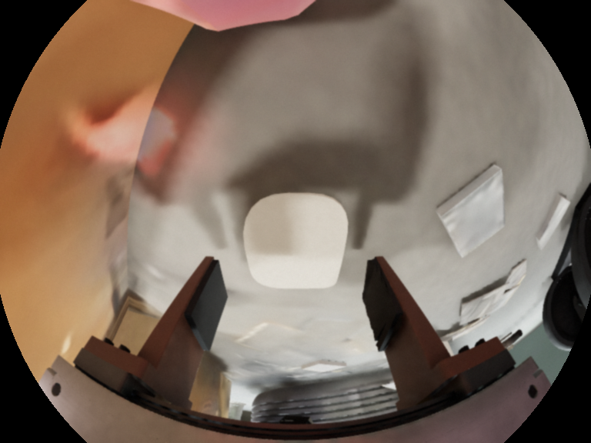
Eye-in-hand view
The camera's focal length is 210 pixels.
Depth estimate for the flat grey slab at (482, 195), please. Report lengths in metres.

0.090 metres

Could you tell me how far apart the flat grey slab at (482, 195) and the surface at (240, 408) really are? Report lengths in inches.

55.5 inches

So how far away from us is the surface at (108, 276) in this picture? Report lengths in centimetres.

10.1 centimetres

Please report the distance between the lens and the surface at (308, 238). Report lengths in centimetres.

10.9 centimetres

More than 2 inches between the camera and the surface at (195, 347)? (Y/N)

Y

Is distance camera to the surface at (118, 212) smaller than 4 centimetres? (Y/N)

N

